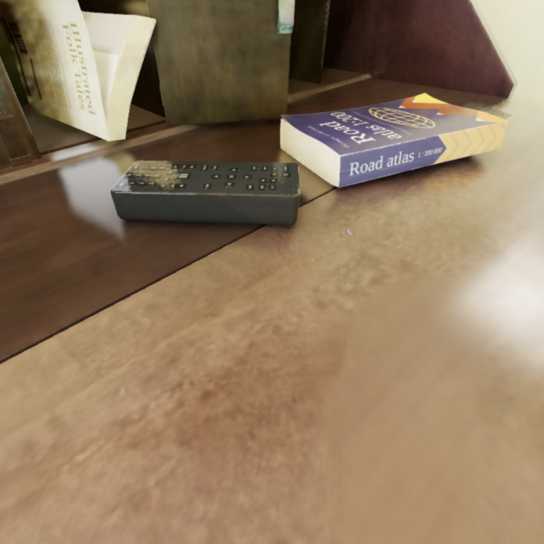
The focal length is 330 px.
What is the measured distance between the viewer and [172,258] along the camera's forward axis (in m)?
0.212

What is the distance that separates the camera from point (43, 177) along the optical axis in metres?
0.296

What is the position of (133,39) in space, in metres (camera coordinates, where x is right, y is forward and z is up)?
(-0.143, 0.313, 0.236)

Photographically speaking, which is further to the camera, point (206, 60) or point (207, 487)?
point (206, 60)

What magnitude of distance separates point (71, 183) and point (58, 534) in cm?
27.4

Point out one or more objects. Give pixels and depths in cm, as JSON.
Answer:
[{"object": "small cabinet door", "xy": [224, 43], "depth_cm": 35.3}, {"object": "remote control", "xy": [179, 199], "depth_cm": 22.8}, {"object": "cream paperback book", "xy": [57, 56], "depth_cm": 32.7}]

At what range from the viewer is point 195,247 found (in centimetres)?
22.2

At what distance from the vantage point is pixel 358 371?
176 millimetres

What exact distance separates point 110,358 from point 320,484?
110 mm

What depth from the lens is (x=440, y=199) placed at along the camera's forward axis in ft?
0.976

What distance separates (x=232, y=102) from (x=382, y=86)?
0.987ft

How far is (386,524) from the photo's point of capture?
0.135m

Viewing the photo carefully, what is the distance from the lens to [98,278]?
0.196m

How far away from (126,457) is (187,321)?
69mm

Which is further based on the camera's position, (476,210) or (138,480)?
(476,210)

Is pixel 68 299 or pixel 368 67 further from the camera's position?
pixel 368 67

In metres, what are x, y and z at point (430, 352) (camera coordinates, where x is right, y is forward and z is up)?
(0.082, 0.191, -0.042)

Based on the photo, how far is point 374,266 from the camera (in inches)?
9.06
